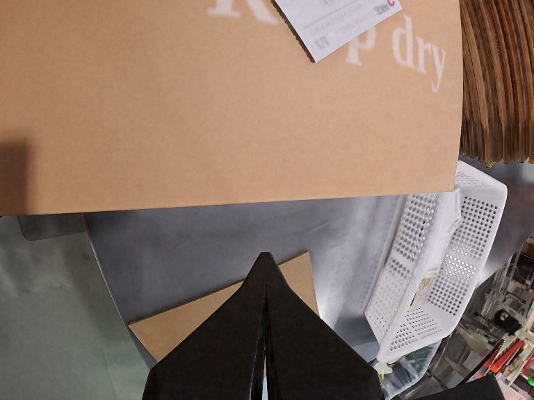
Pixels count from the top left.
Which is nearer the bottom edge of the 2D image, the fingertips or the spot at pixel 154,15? the fingertips
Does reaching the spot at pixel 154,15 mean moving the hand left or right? left
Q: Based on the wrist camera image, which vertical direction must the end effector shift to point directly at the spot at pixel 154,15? up
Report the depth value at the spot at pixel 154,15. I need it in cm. 8.0 cm
